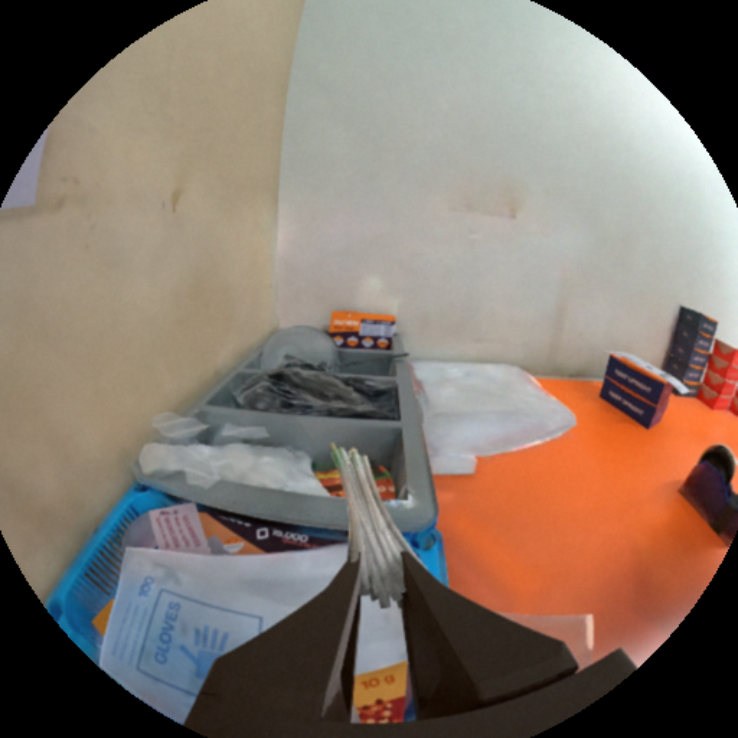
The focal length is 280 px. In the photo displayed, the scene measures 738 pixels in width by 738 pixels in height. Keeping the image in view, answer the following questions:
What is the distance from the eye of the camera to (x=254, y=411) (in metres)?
0.307

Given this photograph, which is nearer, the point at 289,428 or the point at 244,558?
the point at 244,558

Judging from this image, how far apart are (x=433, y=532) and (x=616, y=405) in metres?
0.622

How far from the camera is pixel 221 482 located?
0.654 feet

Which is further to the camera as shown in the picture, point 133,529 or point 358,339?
point 358,339

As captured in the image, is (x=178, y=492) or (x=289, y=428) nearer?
(x=178, y=492)

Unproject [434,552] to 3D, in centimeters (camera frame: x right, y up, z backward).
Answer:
(5.1, -14.4, -18.1)

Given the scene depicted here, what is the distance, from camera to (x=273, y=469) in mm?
247

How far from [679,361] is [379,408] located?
42.12 inches

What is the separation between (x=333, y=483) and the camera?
0.928 feet

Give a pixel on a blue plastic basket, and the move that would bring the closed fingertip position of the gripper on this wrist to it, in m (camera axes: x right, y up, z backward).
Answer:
[139,496], offset (-0.238, -0.053, -0.102)

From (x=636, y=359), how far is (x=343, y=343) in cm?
73.1

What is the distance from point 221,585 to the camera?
130mm

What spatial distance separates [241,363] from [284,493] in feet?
0.997

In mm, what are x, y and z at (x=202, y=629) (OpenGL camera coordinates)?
(-99, -154, -90)

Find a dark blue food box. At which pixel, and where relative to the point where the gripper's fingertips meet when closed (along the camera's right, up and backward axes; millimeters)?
(634, 401), offset (606, 1, -335)

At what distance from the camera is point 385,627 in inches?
4.76

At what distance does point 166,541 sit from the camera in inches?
6.23

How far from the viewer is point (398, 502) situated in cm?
19.6
